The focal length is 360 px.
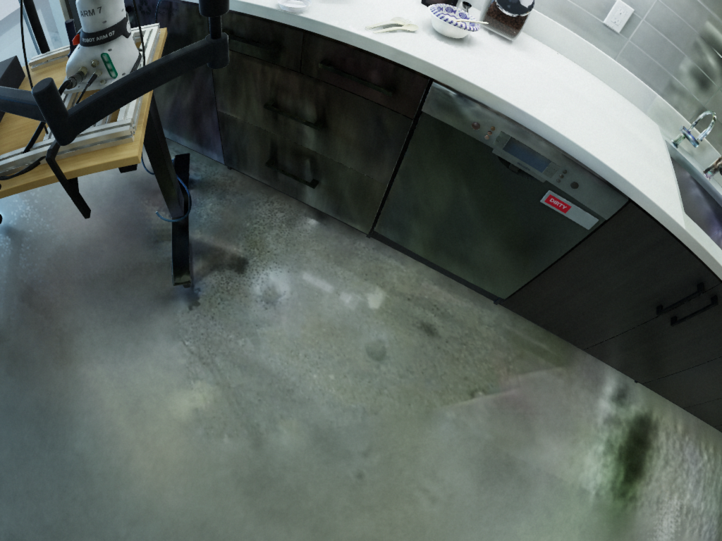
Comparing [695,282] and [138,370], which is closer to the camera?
[695,282]

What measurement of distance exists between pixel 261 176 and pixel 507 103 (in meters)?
1.048

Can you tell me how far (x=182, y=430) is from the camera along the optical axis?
1.063 m

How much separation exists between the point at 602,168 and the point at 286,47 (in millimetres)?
911

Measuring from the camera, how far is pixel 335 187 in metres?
1.318

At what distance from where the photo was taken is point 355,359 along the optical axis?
1295 millimetres

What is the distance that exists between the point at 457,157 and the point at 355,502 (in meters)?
1.150

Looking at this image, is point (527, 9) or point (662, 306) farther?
point (662, 306)

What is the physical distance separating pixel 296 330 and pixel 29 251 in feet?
4.397

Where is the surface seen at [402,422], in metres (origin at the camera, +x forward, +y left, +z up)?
(1.223, -0.151, -0.547)

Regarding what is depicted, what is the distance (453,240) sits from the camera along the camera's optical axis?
1237 mm

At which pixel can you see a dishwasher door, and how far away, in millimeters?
[522,184], 912 millimeters

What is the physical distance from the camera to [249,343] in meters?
1.247

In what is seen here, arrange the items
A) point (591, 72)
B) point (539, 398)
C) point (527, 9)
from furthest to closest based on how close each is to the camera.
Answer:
point (539, 398), point (591, 72), point (527, 9)

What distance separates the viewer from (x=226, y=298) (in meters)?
1.302

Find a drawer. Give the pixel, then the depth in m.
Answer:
[338, 187], 1.313 m

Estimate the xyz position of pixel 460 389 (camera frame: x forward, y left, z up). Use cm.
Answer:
(131.3, -38.2, -46.1)

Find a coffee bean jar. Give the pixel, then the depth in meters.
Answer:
(515, 25), 0.867 meters

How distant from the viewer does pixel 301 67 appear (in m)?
0.924

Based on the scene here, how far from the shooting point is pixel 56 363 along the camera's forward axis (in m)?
1.032

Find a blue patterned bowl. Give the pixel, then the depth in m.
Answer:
(446,15), 0.864 m
